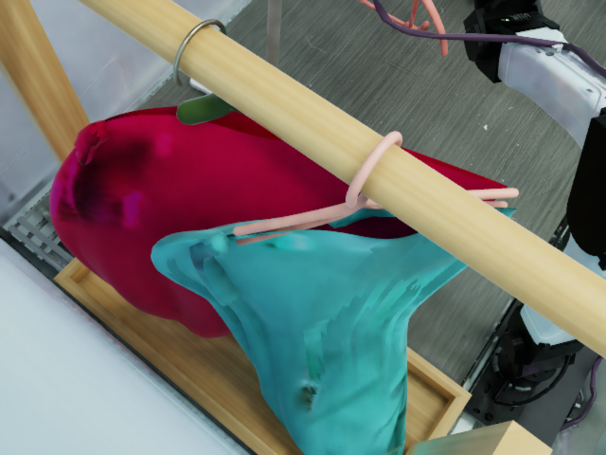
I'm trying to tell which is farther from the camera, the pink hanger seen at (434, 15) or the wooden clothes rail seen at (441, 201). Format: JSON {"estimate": "pink hanger"}
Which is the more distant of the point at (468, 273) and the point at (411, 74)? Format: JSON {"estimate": "point at (411, 74)"}
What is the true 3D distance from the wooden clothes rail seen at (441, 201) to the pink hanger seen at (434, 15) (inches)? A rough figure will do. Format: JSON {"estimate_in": 15}
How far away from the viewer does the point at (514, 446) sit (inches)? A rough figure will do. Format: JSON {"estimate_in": 9}
